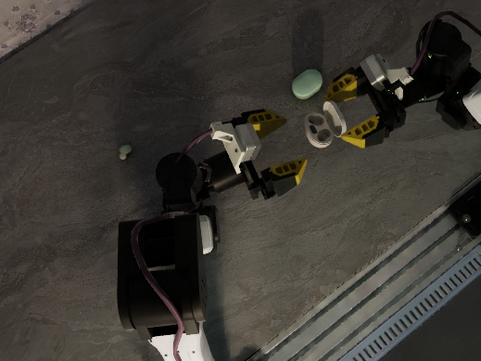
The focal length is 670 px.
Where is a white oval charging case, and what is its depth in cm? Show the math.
Position in the image: (324, 127)
Endpoints: (306, 136), (341, 114)
Span in pixels = √((341 − 306)² + (136 − 114)²) = 41 px
Real span ≈ 6.5 cm
Distance from the camera = focal length × real span ÷ span in pixels = 670 × 6.5 ÷ 41 = 106.2 cm
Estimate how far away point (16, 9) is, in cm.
119.4
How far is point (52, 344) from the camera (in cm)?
108.0
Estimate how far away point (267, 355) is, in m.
1.084
